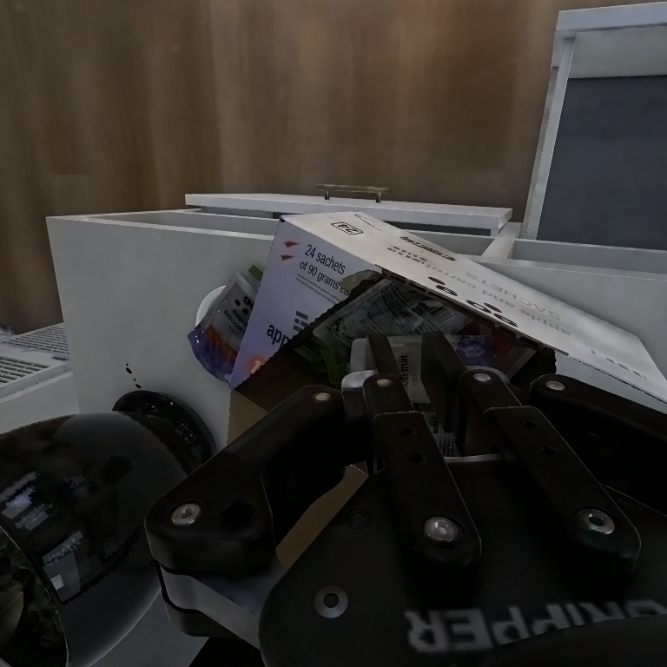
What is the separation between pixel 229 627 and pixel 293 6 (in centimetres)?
113.0

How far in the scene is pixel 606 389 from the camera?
8.64 inches

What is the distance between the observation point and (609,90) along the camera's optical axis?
2.160 ft

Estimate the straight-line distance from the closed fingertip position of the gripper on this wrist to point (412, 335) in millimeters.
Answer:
161

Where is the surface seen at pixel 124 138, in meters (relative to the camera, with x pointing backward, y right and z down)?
(-1.202, -0.580, -0.541)

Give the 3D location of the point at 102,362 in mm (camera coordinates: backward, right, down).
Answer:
(-595, -317, 40)

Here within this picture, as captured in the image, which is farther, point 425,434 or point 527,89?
point 527,89

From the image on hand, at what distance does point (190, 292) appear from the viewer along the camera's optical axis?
0.495 m

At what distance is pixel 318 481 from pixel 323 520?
199mm

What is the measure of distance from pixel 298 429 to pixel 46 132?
161.6cm

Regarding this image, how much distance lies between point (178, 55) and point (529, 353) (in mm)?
1133

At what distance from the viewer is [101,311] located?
56.6 cm

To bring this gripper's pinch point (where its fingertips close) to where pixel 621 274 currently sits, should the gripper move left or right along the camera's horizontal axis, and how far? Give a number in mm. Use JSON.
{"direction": "right", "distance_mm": 190}

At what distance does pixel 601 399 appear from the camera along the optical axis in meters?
0.111

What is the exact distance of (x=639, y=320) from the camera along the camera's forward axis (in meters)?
0.324

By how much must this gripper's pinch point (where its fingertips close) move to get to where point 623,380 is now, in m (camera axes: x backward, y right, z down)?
(-0.046, 0.116, 0.015)

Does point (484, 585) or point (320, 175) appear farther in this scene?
point (320, 175)

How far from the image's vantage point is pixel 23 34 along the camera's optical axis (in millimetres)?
1240

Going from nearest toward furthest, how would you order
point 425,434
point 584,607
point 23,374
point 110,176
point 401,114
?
point 584,607
point 425,434
point 401,114
point 23,374
point 110,176

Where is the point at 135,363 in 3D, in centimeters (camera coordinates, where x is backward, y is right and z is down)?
(-56.8, -26.1, 3.9)

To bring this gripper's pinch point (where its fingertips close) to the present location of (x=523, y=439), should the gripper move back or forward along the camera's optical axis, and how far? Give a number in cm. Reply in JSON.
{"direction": "back", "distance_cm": 8.0}

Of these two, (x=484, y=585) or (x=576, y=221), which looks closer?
(x=484, y=585)

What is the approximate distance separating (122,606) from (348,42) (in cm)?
101.2

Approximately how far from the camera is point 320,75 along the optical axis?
939mm

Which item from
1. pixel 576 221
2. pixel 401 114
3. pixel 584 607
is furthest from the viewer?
pixel 401 114

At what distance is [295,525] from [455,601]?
0.846 feet

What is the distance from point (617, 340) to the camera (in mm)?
294
